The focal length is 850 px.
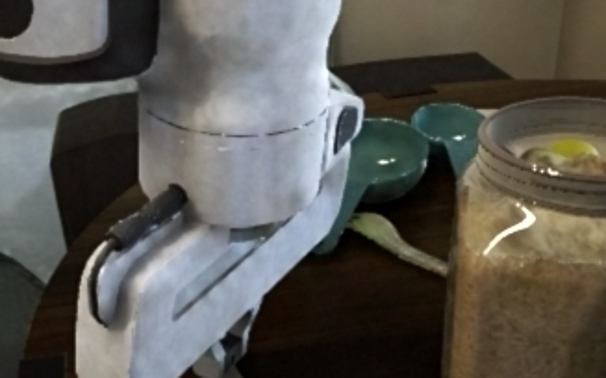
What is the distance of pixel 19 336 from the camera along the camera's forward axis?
157.1cm

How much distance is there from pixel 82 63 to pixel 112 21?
2.3 centimetres

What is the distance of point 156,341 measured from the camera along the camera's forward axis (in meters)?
0.364

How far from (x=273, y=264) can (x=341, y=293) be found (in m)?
0.113

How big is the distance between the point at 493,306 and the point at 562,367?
0.142 ft

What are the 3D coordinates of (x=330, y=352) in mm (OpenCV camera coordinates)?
(16, 96, 501)

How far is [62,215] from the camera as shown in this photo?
1.618 m

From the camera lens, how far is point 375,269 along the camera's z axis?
1.907 ft

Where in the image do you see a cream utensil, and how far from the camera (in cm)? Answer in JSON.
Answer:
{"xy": [382, 230], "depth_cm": 60.4}

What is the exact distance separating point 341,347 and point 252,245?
0.111m

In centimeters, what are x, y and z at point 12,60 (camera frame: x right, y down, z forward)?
(-11.9, -5.3, 33.8)

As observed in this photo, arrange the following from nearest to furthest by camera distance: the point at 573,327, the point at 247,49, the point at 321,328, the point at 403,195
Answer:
1. the point at 247,49
2. the point at 573,327
3. the point at 321,328
4. the point at 403,195

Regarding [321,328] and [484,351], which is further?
[321,328]

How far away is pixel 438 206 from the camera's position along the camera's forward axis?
66.0 centimetres

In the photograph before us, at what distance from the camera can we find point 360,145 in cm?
70.1

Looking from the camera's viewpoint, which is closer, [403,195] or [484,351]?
[484,351]

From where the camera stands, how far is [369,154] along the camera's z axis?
702 mm

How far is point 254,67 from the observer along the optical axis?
0.346 meters
